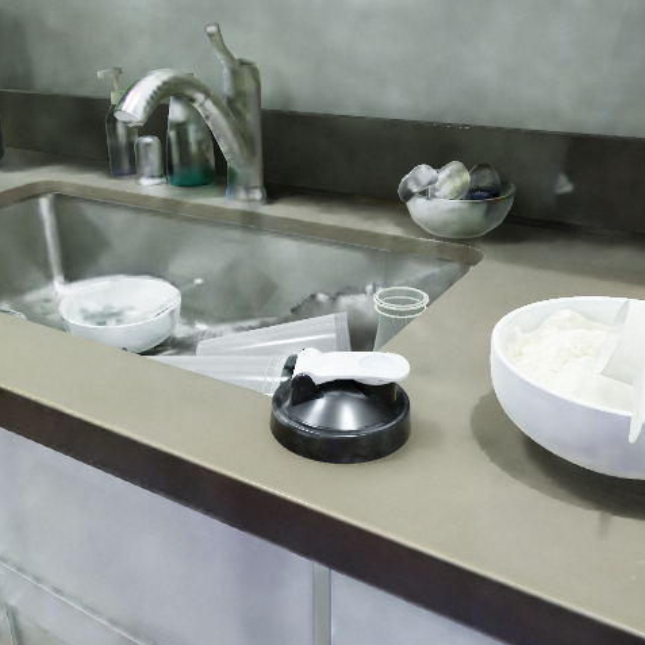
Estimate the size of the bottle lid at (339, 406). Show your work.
Physical span ≈ 9.3 cm
Edges: (272, 402), (411, 411)
Span in the image = √((411 - 272)² + (411 - 402)²) = 139 px
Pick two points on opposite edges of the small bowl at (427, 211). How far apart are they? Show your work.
Physical span ≈ 11.1 cm
Edges: (412, 218), (512, 204)
Span in the image = √((512 - 412)² + (218 - 204)²) = 101 px
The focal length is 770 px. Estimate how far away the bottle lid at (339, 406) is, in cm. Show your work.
Distance from the camera = focal length · physical span / span in the image = 770 · 9.3 / 139 = 51.5 cm
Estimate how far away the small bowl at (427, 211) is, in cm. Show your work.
Distance from the camera = focal length · physical span / span in the image = 770 · 11.1 / 101 = 84.6 cm
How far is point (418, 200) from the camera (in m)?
0.865
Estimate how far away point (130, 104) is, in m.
0.839
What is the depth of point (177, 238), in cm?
109.8
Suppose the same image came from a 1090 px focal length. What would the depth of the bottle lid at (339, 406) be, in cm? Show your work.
Distance from the camera = focal length · physical span / span in the image = 1090 · 9.3 / 139 = 72.9 cm
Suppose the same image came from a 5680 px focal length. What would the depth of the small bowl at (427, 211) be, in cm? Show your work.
Distance from the camera = focal length · physical span / span in the image = 5680 · 11.1 / 101 = 624.2 cm
